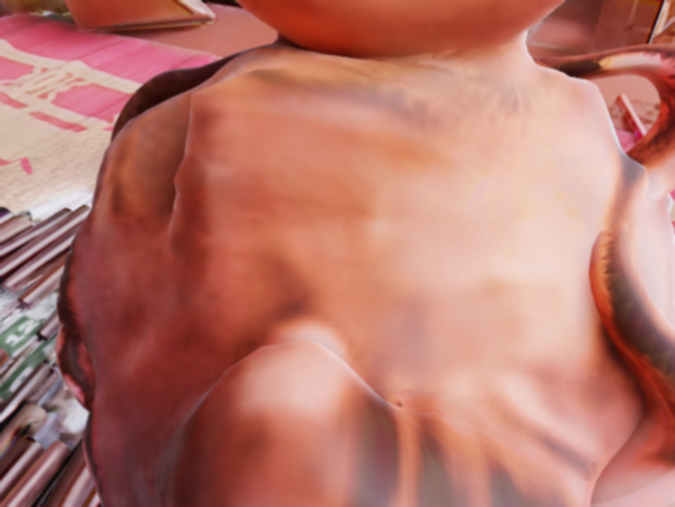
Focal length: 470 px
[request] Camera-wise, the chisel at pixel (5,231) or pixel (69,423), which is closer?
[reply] pixel (69,423)
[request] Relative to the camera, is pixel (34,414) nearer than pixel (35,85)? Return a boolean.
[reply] True
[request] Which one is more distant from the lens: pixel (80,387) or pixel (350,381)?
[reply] pixel (80,387)
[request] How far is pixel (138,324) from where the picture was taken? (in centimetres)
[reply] 6.0
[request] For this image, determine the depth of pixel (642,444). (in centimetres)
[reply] 4.9
